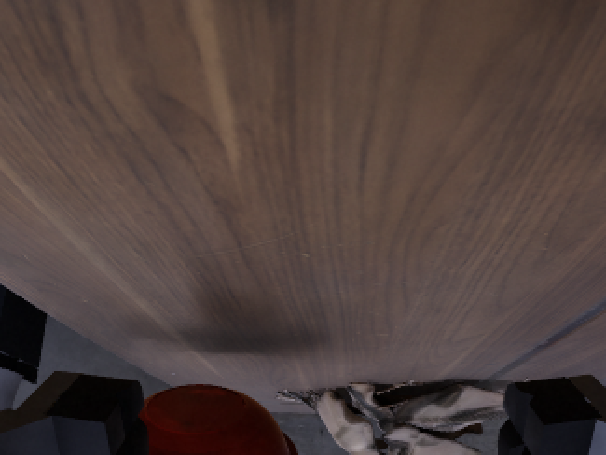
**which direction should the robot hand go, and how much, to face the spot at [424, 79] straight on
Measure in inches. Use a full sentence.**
Before approaching the spot at [424, 79], the arm must first move 1.2 in right and 2.4 in up.

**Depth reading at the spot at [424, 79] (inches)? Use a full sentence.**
The spot at [424, 79] lies at roughly 6.6 in from the camera.

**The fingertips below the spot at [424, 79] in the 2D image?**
Yes.

